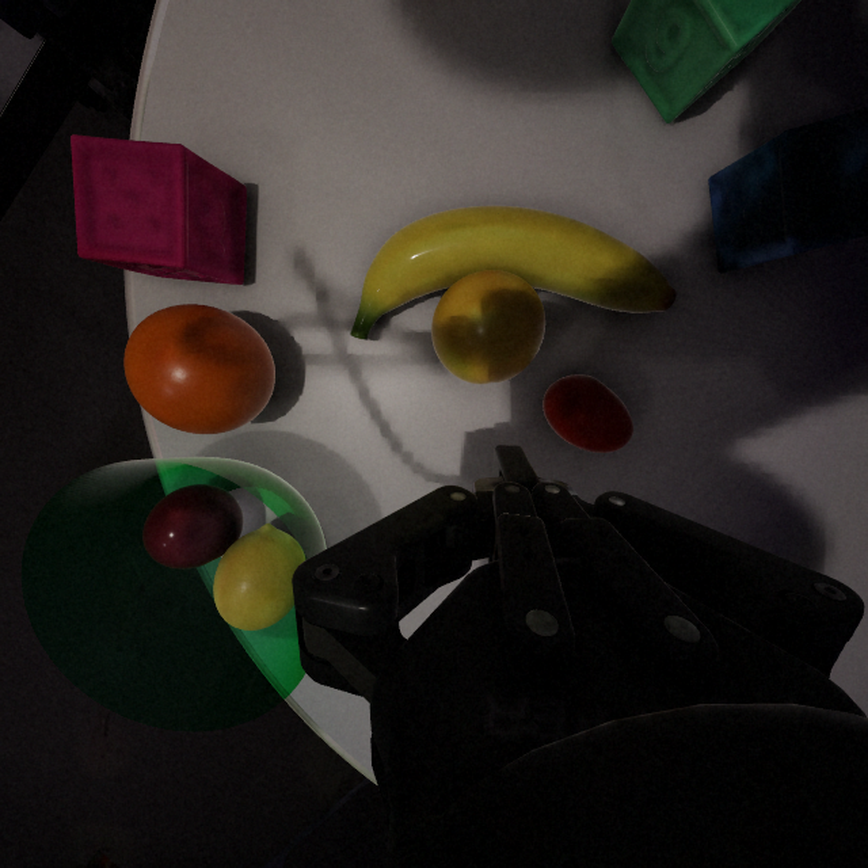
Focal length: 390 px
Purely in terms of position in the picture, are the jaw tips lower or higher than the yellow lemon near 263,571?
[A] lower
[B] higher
B
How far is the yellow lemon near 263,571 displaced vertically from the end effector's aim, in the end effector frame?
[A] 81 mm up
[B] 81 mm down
B
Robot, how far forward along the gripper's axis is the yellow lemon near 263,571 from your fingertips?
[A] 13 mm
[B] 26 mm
B
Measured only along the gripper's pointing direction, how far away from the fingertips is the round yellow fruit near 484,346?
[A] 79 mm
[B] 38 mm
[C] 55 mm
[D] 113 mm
B
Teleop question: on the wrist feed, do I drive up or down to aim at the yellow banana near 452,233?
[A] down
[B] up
B
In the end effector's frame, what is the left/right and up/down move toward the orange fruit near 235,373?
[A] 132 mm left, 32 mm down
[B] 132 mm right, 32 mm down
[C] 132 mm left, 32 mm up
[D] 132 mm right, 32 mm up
C
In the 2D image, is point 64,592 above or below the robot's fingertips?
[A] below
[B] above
A
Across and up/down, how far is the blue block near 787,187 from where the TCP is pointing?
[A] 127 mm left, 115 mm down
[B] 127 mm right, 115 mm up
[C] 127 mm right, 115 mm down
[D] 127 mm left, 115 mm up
B
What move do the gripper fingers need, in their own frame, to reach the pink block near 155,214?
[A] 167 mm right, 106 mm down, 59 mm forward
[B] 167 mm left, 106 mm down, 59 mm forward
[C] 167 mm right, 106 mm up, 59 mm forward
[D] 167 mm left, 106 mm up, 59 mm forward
D
